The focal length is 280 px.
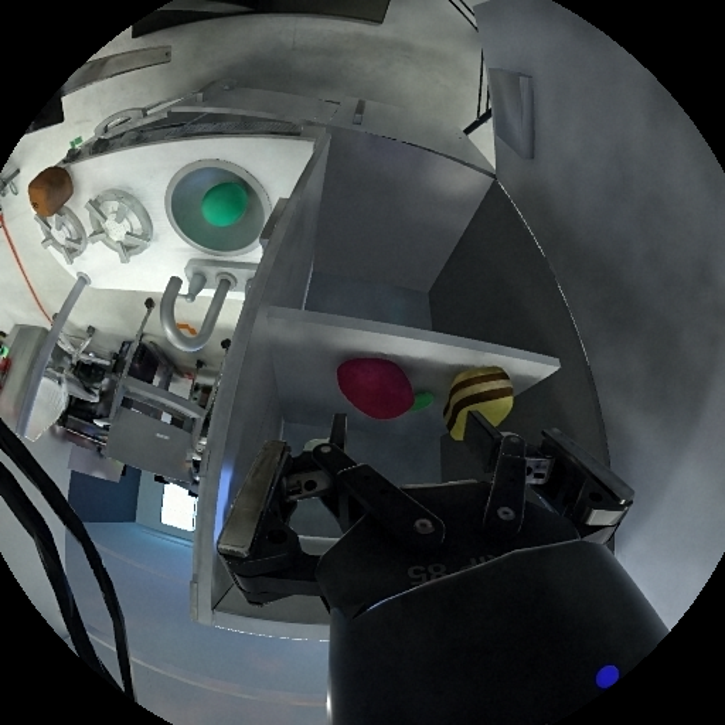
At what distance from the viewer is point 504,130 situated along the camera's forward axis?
199 millimetres

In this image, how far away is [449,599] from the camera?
0.032 m

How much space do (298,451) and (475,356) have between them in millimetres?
274

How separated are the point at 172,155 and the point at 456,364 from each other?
1.297ft

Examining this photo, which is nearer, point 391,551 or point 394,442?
point 391,551

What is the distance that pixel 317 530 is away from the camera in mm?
323

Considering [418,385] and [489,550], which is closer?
[489,550]

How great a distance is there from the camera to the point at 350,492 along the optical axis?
87 millimetres

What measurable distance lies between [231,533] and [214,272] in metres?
0.431

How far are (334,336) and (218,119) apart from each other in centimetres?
55.1

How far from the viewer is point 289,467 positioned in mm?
104

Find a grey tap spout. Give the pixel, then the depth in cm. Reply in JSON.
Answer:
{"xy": [166, 302], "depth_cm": 27.9}

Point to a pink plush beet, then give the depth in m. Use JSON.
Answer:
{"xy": [366, 380], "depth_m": 0.177}

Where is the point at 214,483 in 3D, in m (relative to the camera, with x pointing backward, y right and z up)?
(-0.097, -0.061, -0.050)

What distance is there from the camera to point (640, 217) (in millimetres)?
81

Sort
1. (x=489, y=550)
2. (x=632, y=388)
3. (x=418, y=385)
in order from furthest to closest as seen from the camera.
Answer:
(x=418, y=385), (x=632, y=388), (x=489, y=550)

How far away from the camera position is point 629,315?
0.113m

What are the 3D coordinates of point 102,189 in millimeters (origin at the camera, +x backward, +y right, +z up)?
(-228, -380, 254)

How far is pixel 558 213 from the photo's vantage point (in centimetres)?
17.7
